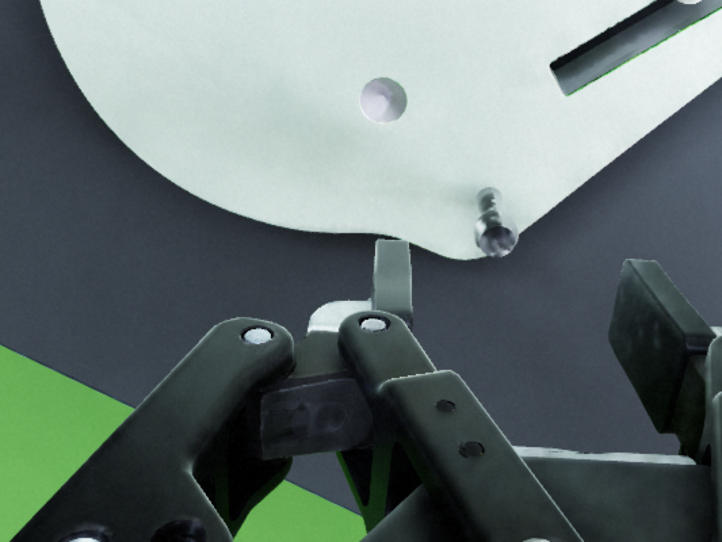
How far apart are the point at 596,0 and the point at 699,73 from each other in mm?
36

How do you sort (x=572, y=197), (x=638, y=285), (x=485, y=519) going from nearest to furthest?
1. (x=485, y=519)
2. (x=638, y=285)
3. (x=572, y=197)

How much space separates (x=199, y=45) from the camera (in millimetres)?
200

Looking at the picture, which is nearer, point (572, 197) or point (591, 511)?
point (591, 511)

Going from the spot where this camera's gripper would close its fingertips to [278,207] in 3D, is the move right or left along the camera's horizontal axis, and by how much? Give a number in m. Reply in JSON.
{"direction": "left", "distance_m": 0.060}

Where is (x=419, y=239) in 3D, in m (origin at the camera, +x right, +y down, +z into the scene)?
(0.018, -0.010, 0.229)

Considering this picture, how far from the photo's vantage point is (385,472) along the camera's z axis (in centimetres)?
10.6

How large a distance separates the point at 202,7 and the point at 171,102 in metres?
0.03

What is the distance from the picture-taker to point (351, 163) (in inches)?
8.51

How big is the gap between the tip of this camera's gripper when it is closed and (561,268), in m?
0.09

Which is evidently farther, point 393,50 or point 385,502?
point 393,50

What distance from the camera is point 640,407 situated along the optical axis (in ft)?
0.95

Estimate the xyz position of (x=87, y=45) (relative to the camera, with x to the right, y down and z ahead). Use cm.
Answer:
(-7.3, -6.1, 20.2)

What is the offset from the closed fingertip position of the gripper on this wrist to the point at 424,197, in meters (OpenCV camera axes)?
(-0.016, -0.025, 0.047)

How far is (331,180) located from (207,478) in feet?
0.42

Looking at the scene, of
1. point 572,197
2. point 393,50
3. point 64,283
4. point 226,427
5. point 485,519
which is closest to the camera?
point 485,519

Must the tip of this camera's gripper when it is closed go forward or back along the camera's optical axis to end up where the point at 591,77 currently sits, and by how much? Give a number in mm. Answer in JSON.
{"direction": "forward", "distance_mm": 27}

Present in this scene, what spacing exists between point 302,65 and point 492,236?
0.226ft

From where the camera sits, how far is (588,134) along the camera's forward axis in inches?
8.16

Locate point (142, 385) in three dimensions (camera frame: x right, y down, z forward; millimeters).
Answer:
(-86, 45, 298)

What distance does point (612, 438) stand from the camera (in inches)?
11.83

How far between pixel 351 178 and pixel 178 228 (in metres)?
0.07

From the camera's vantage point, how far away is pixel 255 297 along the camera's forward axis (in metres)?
0.27

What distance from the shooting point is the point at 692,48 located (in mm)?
193

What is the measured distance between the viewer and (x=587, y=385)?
0.937 ft

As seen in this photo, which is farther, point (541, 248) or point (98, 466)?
point (541, 248)
